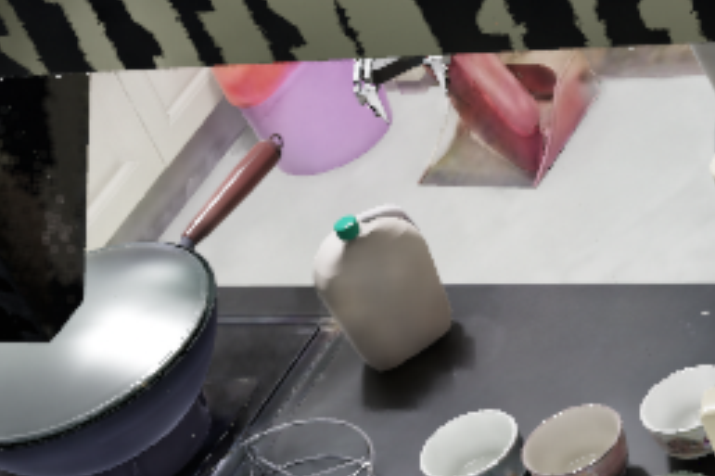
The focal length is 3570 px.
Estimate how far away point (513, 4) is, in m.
3.054
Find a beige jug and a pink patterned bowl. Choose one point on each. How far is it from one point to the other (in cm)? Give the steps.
Beige jug: pixel (368, 260), depth ≈ 402.9 cm
Pink patterned bowl: pixel (593, 441), depth ≈ 381.1 cm
Offset in the image plane ≈ 31.8 cm
Depth offset = 402.9 − 381.1 = 21.8 cm
Straight-line distance = √(offset in the image plane² + depth offset²) = √(31.8² + 21.8²) = 38.6 cm
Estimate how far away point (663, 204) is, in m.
5.613
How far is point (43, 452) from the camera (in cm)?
392.9
